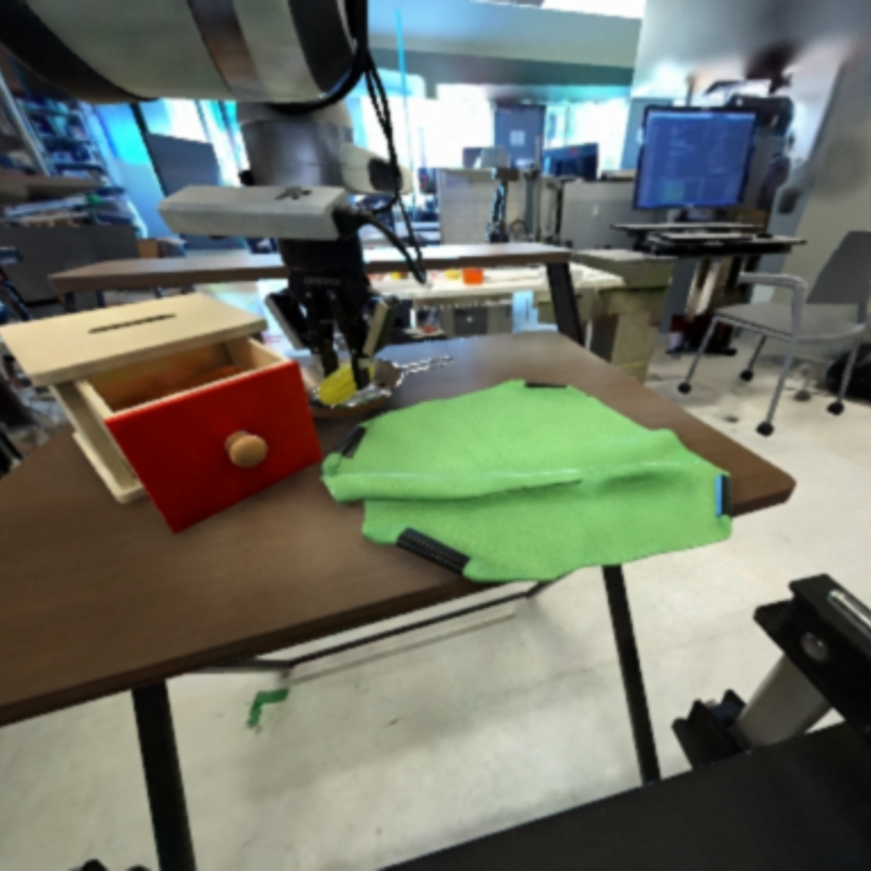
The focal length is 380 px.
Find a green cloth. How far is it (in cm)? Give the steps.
Position in the image: (565, 488)
Edge pixels: (365, 518), (682, 446)
Span in the image = sqrt((682 - 365)**2 + (518 - 446)**2) = 325 px
Physical span ~ 27.8 cm
Distance from the camera = focal length * physical span / span in the image = 380 * 27.8 / 325 = 32.5 cm
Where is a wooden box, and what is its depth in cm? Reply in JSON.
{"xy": [205, 466], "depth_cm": 26.4}
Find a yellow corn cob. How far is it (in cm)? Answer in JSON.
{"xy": [339, 382], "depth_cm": 40.0}
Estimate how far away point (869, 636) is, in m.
0.113
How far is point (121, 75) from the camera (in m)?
0.209
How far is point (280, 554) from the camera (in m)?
0.252
